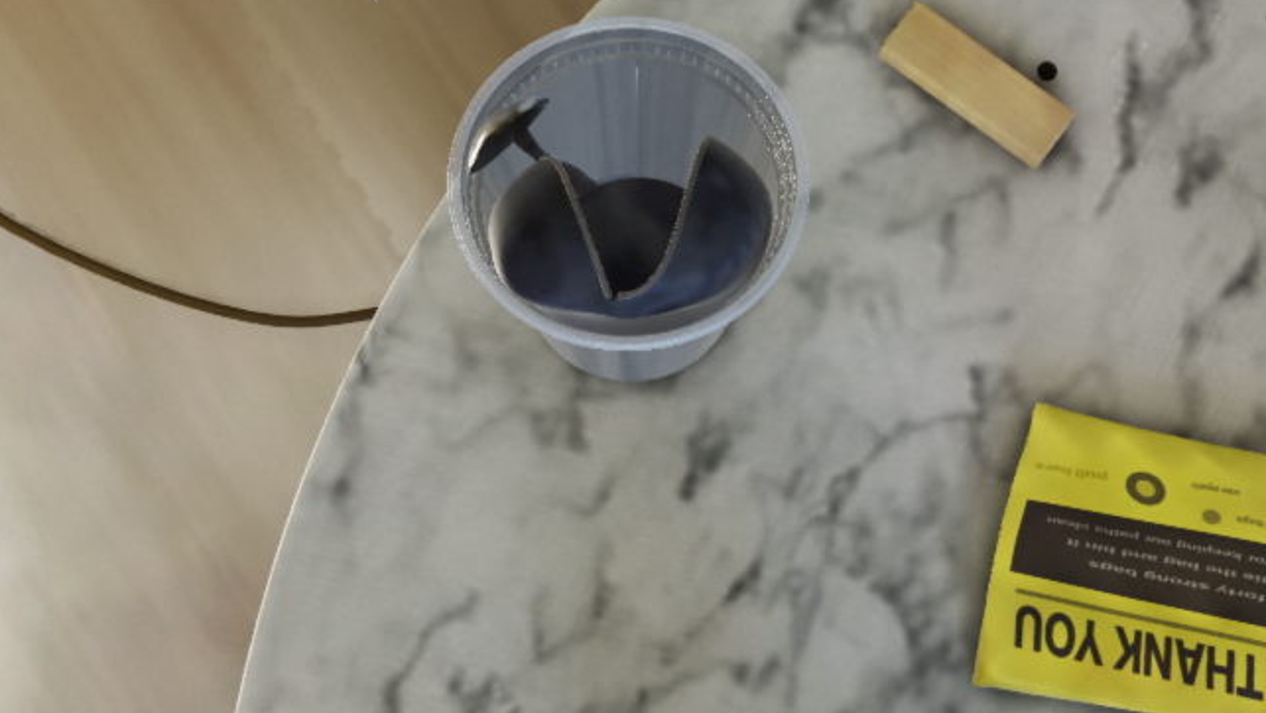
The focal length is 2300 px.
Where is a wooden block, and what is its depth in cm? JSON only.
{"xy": [1020, 103], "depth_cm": 89.2}
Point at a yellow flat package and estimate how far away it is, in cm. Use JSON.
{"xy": [1135, 554], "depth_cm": 83.7}
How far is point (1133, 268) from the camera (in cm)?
89.0
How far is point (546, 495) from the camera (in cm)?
84.0
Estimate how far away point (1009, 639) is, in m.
0.82
